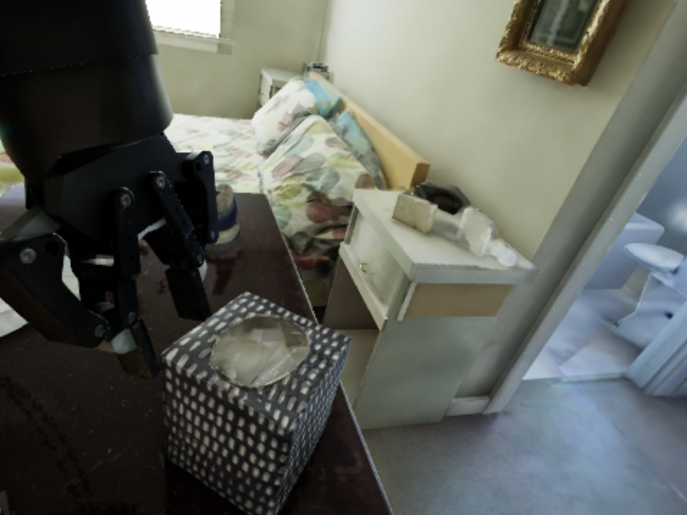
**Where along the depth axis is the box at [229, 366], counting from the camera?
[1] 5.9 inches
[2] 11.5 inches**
[2]

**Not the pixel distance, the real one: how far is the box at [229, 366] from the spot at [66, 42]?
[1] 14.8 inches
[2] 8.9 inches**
[2]

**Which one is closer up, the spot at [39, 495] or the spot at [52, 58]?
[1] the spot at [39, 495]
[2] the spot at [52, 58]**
[2]

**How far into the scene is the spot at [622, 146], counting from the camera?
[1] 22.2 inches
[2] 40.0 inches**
[2]

